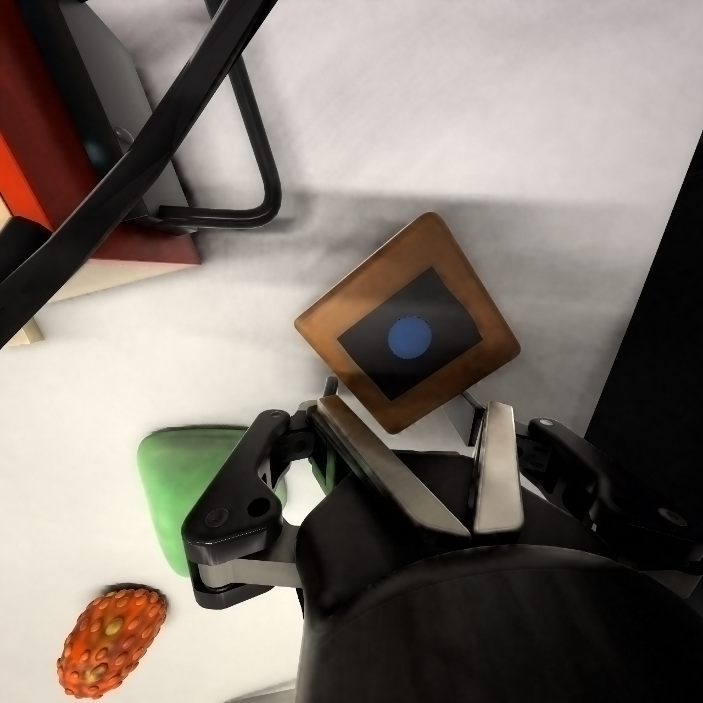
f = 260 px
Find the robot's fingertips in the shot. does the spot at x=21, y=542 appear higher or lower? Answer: Lower.
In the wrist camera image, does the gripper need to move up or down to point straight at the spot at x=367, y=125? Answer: Up.
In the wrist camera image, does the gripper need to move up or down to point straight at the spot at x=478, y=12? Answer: Up.
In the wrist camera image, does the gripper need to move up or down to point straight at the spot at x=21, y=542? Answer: Down.
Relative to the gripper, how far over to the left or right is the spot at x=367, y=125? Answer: 1.7 cm to the left.
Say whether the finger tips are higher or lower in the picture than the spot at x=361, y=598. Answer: Higher.
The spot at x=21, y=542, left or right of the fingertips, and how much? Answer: 32.3 cm to the left.
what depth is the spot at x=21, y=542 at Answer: 23.5 cm.
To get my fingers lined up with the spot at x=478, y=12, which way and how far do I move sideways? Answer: 3.5 cm to the right.
